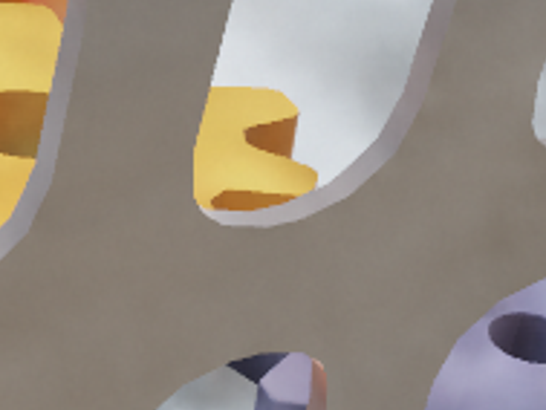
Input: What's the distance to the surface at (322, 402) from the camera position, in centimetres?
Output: 14.7
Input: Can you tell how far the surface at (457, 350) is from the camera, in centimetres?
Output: 21.2
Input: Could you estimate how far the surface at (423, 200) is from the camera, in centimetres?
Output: 14.0
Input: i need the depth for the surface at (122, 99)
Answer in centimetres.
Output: 11.9
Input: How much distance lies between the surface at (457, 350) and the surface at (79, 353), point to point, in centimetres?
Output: 8.7
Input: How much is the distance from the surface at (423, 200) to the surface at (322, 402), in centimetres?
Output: 1.6
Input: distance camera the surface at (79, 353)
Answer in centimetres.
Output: 13.0
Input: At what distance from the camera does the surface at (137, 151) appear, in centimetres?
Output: 12.2
